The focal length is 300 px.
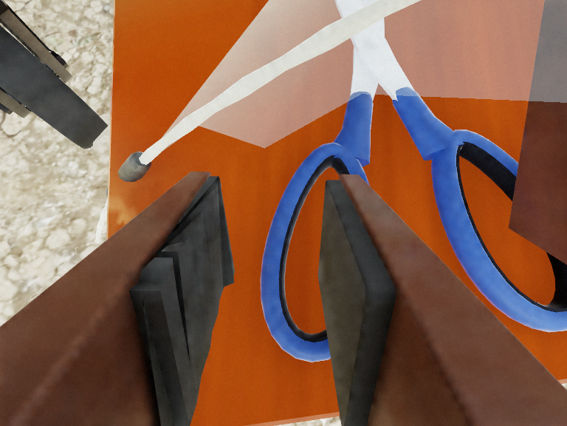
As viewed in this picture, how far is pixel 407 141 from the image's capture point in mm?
102

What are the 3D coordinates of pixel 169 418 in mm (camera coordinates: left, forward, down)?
(15, 39, 27)

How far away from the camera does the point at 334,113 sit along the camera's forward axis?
10.5cm

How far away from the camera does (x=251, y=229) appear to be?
9.4 cm

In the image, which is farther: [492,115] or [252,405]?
[492,115]

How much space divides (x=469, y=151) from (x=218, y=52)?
94 mm

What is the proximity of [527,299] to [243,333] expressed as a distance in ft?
0.26

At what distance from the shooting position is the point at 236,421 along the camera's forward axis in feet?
0.26

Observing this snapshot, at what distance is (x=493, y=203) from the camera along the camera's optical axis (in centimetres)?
9.7

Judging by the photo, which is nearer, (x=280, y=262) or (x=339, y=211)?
(x=339, y=211)

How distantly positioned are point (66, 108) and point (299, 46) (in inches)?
15.00

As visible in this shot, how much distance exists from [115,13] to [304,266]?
0.395 ft

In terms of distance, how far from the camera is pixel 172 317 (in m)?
0.03

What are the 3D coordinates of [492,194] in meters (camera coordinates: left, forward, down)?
(-0.069, 0.097, -0.006)

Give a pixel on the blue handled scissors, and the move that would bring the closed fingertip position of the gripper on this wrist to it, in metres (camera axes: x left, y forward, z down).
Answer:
(424,132), offset (-0.047, 0.027, -0.030)

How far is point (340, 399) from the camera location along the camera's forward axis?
0.04 meters

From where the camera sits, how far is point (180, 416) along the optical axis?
0.04 meters

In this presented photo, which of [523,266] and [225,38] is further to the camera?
[225,38]
